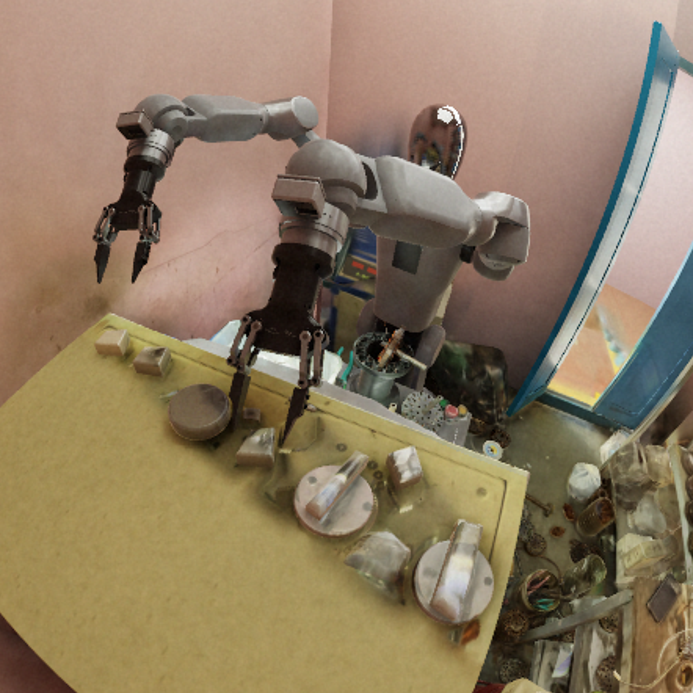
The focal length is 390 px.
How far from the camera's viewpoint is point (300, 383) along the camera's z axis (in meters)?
0.38

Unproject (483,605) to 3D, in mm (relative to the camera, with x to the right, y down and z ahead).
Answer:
(134, 230, 284)

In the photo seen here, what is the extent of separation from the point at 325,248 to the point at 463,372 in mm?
1811

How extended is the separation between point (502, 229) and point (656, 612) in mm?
985

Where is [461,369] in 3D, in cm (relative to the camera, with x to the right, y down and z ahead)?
(63.7, 11.5, 207.8)

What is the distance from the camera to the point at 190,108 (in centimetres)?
56.1

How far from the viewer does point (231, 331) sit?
2.667 feet

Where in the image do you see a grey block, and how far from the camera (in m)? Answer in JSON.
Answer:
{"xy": [259, 447], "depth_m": 0.375}

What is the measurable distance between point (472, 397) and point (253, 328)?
1806 millimetres

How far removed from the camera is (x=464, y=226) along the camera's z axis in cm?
50.3

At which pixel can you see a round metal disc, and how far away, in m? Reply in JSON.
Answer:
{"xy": [441, 580], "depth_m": 0.291}

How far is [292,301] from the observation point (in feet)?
1.25

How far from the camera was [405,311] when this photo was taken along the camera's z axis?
1.08 m

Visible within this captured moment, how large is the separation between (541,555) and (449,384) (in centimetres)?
100.0

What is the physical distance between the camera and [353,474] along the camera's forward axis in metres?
0.37

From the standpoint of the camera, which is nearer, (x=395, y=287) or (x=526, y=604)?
(x=395, y=287)

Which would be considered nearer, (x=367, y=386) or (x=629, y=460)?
(x=367, y=386)

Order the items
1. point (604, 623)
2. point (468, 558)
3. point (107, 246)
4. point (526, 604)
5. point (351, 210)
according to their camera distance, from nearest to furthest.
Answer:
1. point (468, 558)
2. point (351, 210)
3. point (107, 246)
4. point (604, 623)
5. point (526, 604)

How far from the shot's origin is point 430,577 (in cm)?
30.3
